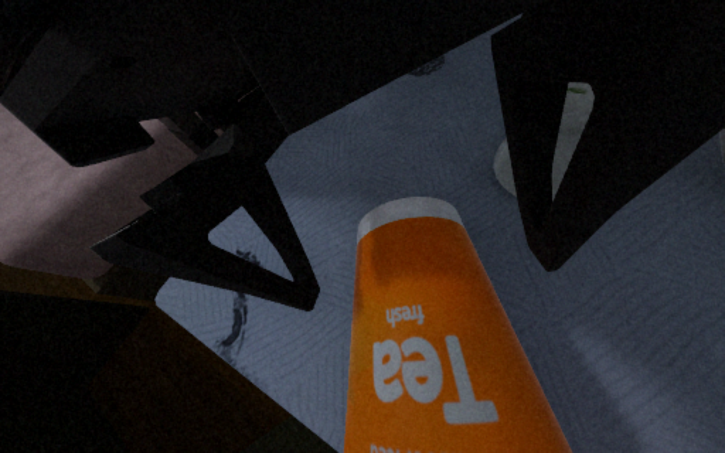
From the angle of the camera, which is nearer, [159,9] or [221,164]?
[159,9]

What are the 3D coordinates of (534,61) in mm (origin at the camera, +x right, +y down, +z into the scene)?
(42, -40, 53)

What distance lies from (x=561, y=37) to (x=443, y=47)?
0.122 feet

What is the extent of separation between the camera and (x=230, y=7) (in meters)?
0.027

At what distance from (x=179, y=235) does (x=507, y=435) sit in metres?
0.107

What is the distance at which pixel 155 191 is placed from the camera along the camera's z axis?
7.4 cm

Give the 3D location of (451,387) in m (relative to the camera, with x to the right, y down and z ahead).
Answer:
(0.025, 0.045, 0.062)

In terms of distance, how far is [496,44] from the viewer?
0.232 ft

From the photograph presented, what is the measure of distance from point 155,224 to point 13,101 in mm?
32

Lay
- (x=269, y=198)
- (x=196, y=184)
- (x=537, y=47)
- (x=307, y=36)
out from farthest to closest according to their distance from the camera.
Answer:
(x=269, y=198)
(x=196, y=184)
(x=537, y=47)
(x=307, y=36)

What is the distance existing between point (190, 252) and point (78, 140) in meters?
0.035

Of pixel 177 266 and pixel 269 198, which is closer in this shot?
pixel 177 266

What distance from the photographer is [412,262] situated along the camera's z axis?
87 millimetres

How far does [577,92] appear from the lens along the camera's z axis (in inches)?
4.60

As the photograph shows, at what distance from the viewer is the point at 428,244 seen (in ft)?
0.297

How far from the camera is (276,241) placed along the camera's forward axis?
109 millimetres

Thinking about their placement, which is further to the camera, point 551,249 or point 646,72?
point 551,249

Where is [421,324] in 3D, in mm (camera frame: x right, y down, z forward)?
(20, 33, 73)

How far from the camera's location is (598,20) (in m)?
0.035

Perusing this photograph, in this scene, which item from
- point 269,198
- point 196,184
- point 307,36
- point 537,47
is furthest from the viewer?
point 269,198

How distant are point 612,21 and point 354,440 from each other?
113mm

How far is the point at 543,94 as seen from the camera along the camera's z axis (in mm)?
67

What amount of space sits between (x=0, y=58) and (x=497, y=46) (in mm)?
254
